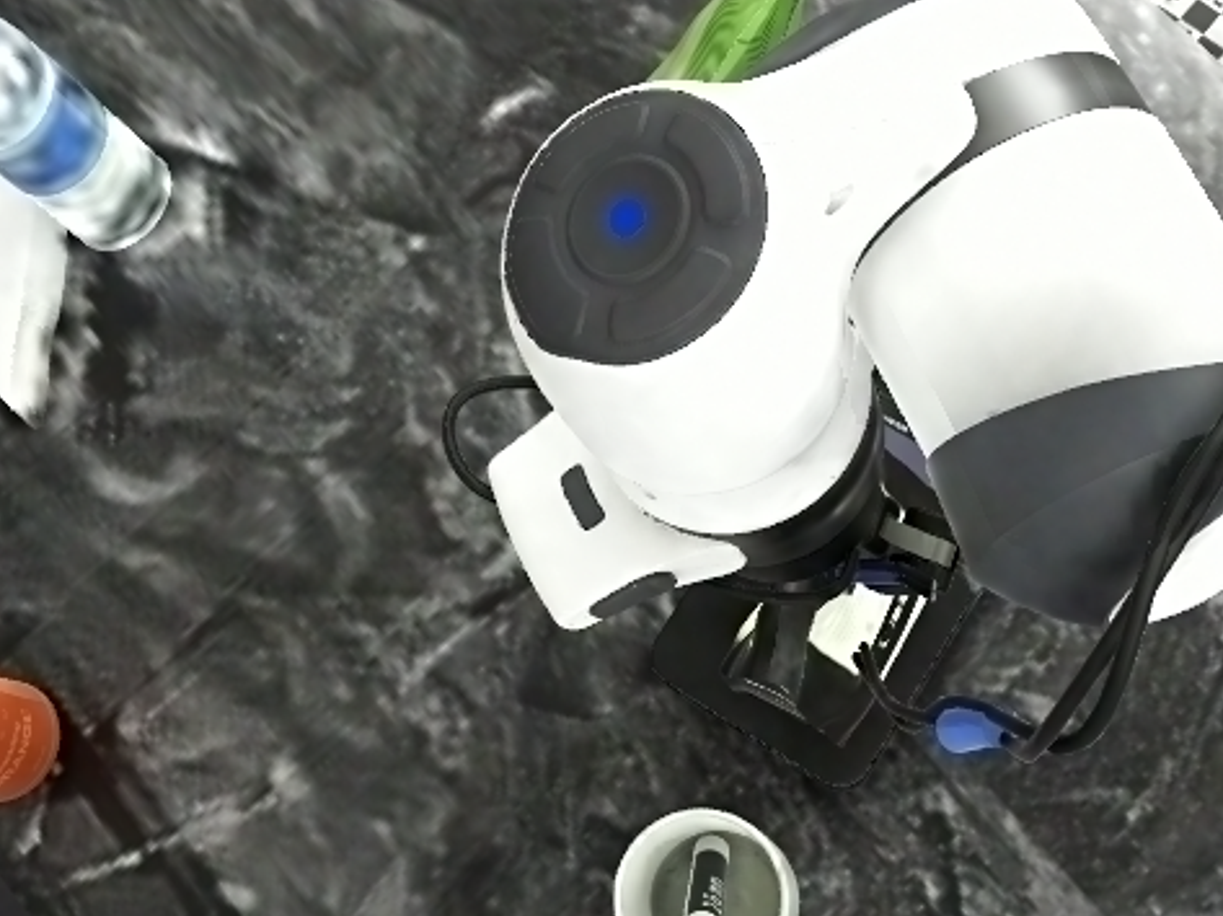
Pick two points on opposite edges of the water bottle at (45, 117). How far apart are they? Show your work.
True size ≈ 6.6 cm
Edge pixels: (0, 173), (77, 80)
Apparent size = sqrt((77 - 0)^2 + (173 - 80)^2) = 121 px
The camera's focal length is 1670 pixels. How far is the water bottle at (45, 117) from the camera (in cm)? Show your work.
Distance = focal length * true size / apparent size = 1670 * 6.6 / 121 = 91.1 cm
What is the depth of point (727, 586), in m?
0.579
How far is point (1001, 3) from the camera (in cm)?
42.9
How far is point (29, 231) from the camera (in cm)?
97.9
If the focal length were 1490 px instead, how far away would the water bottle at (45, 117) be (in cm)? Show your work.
Distance = focal length * true size / apparent size = 1490 * 6.6 / 121 = 81.3 cm
